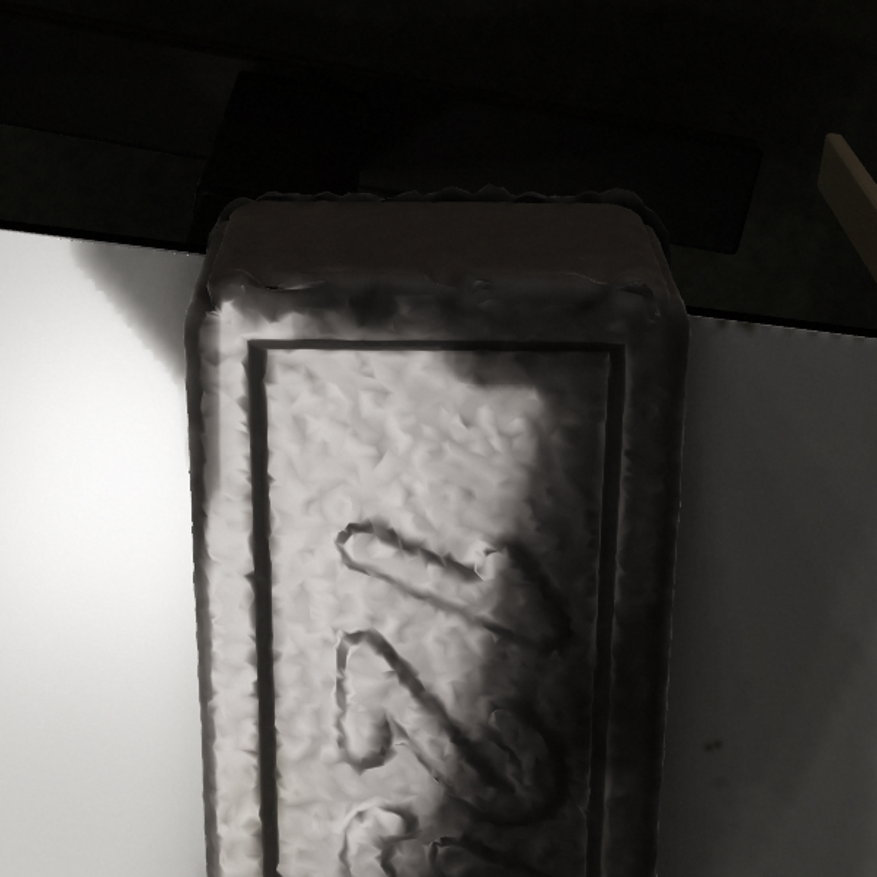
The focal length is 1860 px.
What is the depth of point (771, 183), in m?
1.257
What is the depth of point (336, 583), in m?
0.191
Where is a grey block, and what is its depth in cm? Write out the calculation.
Pixel: (405, 712)
Endpoints: (192, 573), (674, 573)
Span in pixels = 674 - 192 = 482 px
Real span: about 4.9 cm
Distance = focal length * real span / span in pixels = 1860 * 4.9 / 482 = 18.9 cm
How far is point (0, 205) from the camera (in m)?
1.254
